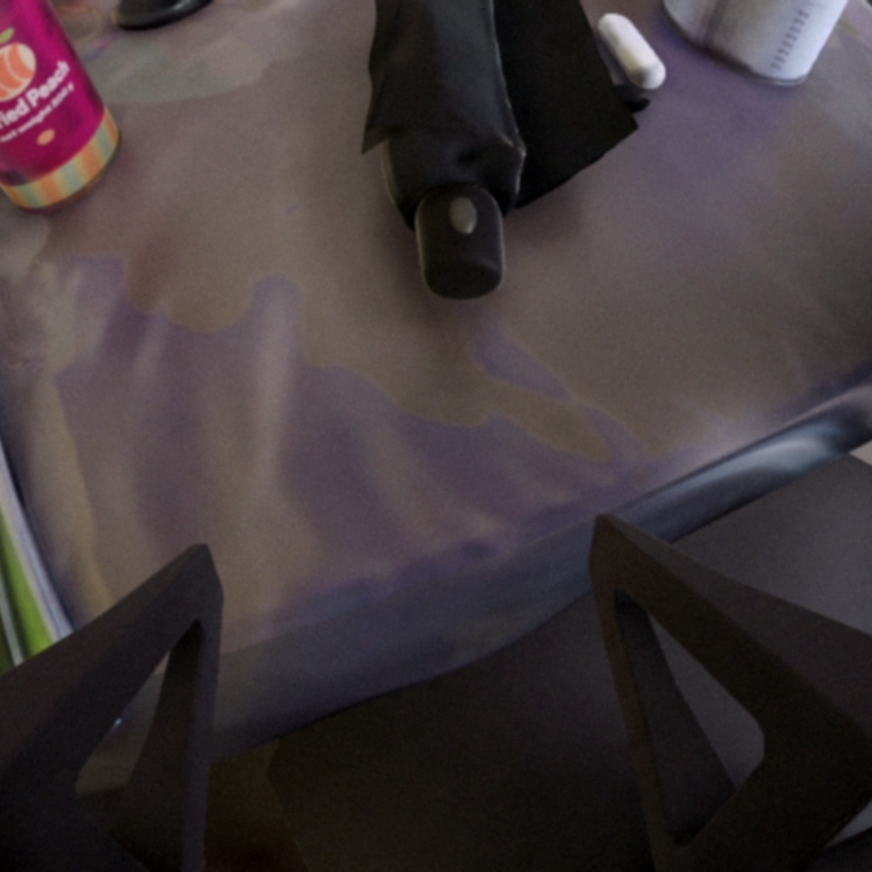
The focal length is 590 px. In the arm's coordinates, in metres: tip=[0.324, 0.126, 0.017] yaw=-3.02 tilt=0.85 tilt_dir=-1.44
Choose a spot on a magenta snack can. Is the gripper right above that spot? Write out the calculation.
Magenta snack can: at (49, 95)
Where the gripper would land: (410, 588)
Error right in the picture ≈ -0.158 m
Error up in the picture ≈ 0.233 m
Picture right, in the arm's axes = (cos(yaw), sin(yaw)) = (cos(-3.02), sin(-3.02)) = (-0.993, -0.121)
Picture up, in the arm's axes = (-sin(yaw), cos(yaw)) = (0.121, -0.993)
Move = error right · picture right + error up · picture up = -0.158 · (-0.993, -0.121) + 0.233 · (0.121, -0.993) = (0.185, -0.212) m
Target = tip + move = (0.324, 0.126) + (0.185, -0.212) = (0.509, -0.086) m
Distance to move = √(0.185² + (-0.212)²) = 0.281 m
Lined up (within 0.02 m)? 0.281 ≥ 0.02, so no
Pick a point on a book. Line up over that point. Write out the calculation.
Book: at (20, 590)
Where the gripper would land: (410, 588)
Error right in the picture ≈ -0.153 m
Error up in the picture ≈ 0.002 m
Picture right, in the arm's axes = (cos(yaw), sin(yaw)) = (cos(-3.02), sin(-3.02)) = (-0.993, -0.121)
Picture up, in the arm's axes = (-sin(yaw), cos(yaw)) = (0.121, -0.993)
Move = error right · picture right + error up · picture up = -0.153 · (-0.993, -0.121) + 0.002 · (0.121, -0.993) = (0.152, 0.017) m
Target = tip + move = (0.324, 0.126) + (0.152, 0.017) = (0.476, 0.143) m
Distance to move = √(0.152² + 0.017²) = 0.153 m
Lined up before moving (within 0.02 m)? 0.153 ≥ 0.02, so no
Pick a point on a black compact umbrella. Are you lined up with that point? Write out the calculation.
Black compact umbrella: at (508, 68)
Where the gripper would land: (410, 588)
Error right in the picture ≈ 0.079 m
Error up in the picture ≈ 0.263 m
Picture right, in the arm's axes = (cos(yaw), sin(yaw)) = (cos(-3.02), sin(-3.02)) = (-0.993, -0.121)
Picture up, in the arm's axes = (-sin(yaw), cos(yaw)) = (0.121, -0.993)
Move = error right · picture right + error up · picture up = 0.079 · (-0.993, -0.121) + 0.263 · (0.121, -0.993) = (-0.047, -0.271) m
Target = tip + move = (0.324, 0.126) + (-0.047, -0.271) = (0.277, -0.145) m
Distance to move = √((-0.047)² + (-0.271)²) = 0.275 m
Lined up (within 0.02 m)? 0.275 ≥ 0.02, so no
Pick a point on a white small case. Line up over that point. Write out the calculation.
White small case: at (638, 59)
Where the gripper would land: (410, 588)
Error right in the picture ≈ 0.164 m
Error up in the picture ≈ 0.282 m
Picture right, in the arm's axes = (cos(yaw), sin(yaw)) = (cos(-3.02), sin(-3.02)) = (-0.993, -0.121)
Picture up, in the arm's axes = (-sin(yaw), cos(yaw)) = (0.121, -0.993)
Move = error right · picture right + error up · picture up = 0.164 · (-0.993, -0.121) + 0.282 · (0.121, -0.993) = (-0.129, -0.300) m
Target = tip + move = (0.324, 0.126) + (-0.129, -0.300) = (0.195, -0.174) m
Distance to move = √((-0.129)² + (-0.300)²) = 0.327 m
Lined up before moving (within 0.02 m)? 0.327 ≥ 0.02, so no
